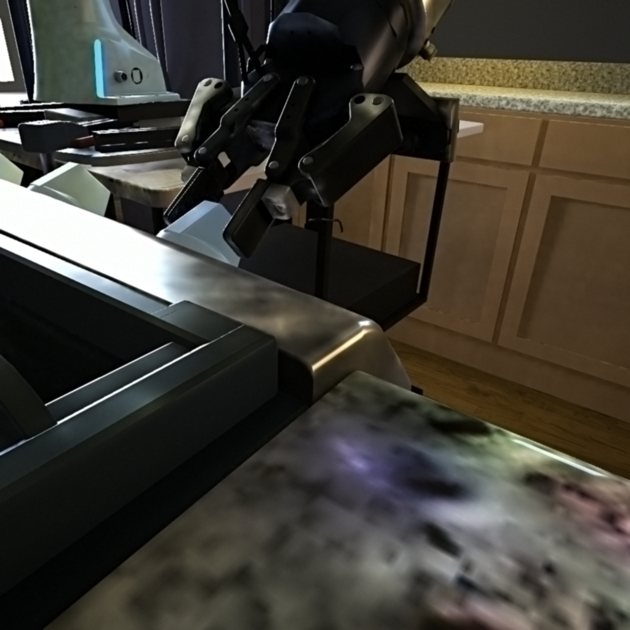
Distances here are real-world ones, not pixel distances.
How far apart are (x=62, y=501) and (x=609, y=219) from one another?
1634 millimetres

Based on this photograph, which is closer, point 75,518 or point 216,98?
point 75,518

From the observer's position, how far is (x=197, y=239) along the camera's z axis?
0.253m

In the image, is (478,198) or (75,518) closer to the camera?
(75,518)

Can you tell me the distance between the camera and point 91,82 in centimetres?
72.8

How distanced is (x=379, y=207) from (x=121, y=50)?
1.210 m

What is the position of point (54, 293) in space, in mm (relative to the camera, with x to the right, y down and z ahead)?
(-92, -8, 178)

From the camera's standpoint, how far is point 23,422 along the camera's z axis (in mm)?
103

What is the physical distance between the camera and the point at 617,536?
0.368ft

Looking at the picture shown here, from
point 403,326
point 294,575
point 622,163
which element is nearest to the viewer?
point 294,575

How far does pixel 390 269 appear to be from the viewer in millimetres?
1249

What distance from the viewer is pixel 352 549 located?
0.351 ft

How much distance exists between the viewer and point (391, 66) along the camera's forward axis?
0.301 meters

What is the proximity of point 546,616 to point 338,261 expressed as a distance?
1.199 meters

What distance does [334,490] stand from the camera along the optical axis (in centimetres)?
12.1

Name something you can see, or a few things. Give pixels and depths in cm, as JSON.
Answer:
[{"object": "stove grate", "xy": [149, 437], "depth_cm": 11.3}]

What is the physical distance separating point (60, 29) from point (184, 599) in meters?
0.823

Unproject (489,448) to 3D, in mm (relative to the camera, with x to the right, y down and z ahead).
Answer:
(47, 36, 137)
